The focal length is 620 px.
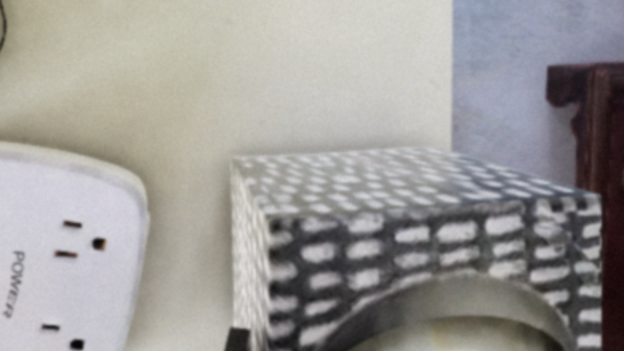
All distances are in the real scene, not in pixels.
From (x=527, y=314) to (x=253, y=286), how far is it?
0.295 feet

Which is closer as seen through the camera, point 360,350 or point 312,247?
point 312,247

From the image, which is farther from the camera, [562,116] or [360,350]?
[562,116]

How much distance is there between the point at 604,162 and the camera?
3.383ft

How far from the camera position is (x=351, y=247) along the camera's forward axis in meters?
0.184

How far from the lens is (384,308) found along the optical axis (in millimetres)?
190

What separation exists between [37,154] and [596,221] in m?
0.214

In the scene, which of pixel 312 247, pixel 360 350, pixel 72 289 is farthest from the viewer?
pixel 72 289

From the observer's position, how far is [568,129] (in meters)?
1.149

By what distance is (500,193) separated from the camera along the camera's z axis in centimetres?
20.7

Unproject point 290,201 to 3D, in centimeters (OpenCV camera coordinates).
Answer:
(-0.7, 0.8, 20.1)

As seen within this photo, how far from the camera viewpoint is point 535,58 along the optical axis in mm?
1105

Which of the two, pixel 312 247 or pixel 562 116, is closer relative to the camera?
pixel 312 247

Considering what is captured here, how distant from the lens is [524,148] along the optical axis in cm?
113.2

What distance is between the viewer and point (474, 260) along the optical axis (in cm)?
19.5

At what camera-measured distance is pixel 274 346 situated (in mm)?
184

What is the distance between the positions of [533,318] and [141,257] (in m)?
0.162

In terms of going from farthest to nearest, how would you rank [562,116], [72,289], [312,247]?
[562,116], [72,289], [312,247]

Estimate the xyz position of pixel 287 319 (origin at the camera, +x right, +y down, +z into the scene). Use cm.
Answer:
(-0.7, 4.2, 18.3)

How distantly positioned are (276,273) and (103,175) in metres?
0.116

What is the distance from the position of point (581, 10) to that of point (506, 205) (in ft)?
3.461

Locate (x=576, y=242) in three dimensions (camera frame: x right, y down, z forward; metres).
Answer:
(0.085, 0.021, 0.204)

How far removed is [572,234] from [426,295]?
0.052 metres
